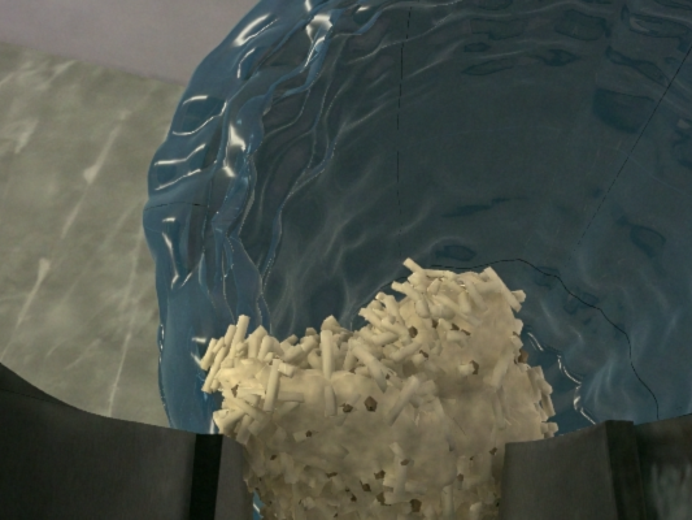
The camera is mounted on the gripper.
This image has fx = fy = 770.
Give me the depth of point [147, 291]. Around 49.2 centimeters.
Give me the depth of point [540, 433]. Around 10.4 centimeters.
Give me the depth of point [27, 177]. Around 53.0 centimeters.
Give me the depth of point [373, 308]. Around 10.6 centimeters.
